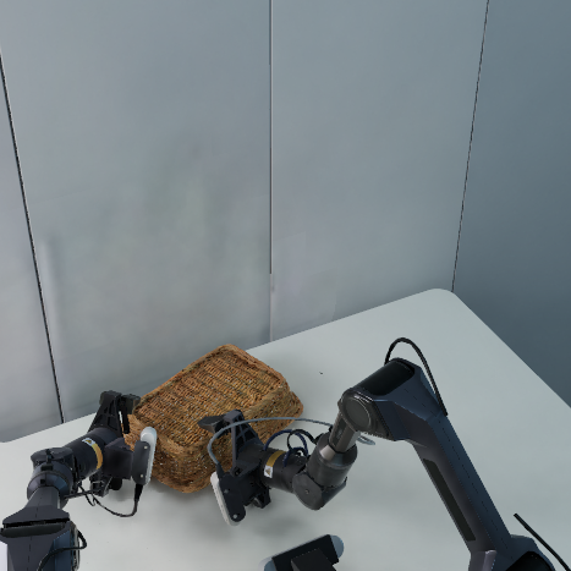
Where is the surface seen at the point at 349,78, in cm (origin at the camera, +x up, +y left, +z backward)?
(33.1, -10.2, -189.4)

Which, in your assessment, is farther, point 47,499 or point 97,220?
point 97,220

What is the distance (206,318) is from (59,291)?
0.29m

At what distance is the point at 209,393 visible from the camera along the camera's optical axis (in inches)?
75.11

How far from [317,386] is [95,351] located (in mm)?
382

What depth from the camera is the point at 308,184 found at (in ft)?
6.49

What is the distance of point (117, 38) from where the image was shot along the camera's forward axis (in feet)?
5.43

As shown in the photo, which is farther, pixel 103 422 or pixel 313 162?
pixel 313 162

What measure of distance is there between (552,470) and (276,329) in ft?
1.83

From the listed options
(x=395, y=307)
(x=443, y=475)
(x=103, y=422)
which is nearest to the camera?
(x=443, y=475)

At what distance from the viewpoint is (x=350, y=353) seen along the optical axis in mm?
2085

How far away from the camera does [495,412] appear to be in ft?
6.46

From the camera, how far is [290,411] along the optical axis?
76.24 inches

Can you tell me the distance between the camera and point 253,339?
6.962 feet

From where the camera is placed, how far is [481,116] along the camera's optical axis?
2.09 metres

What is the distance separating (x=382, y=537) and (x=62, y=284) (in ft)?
2.07

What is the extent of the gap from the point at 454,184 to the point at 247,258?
0.42 m

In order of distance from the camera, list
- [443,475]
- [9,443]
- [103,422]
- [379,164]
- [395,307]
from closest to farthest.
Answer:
[443,475], [103,422], [9,443], [379,164], [395,307]

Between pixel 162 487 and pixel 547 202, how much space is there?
0.97 m

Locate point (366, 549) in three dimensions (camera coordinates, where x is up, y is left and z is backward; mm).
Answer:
(-392, -120, -1737)

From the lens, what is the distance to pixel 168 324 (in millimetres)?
2002

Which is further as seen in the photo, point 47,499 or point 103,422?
point 103,422

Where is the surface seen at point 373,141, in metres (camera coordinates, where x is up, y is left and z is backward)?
(0.244, -0.149, -1.994)
